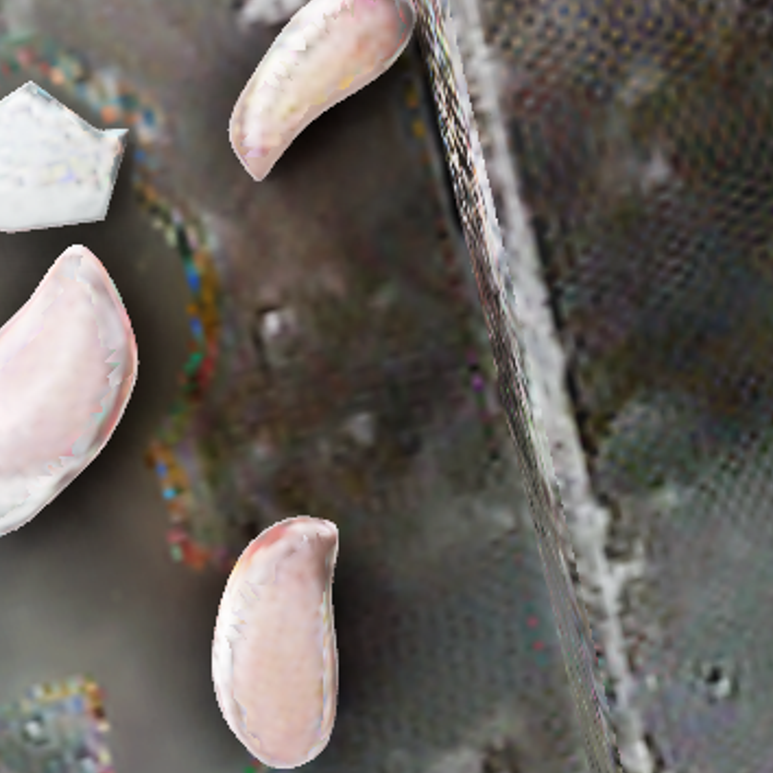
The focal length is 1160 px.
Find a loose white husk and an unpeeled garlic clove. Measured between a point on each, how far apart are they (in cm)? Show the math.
Loose white husk: pixel (42, 151), depth ≈ 12.4 cm
Unpeeled garlic clove: pixel (258, 697), depth ≈ 12.5 cm
Offset across the image ≈ 6.3 cm
Depth offset = 12.5 - 12.4 = 0.1 cm
Straight-line distance = √(offset across the image² + depth offset²) = √(6.3² + 0.1²) = 6.3 cm
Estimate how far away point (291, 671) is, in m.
0.125
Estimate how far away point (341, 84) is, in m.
0.115
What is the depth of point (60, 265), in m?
0.121
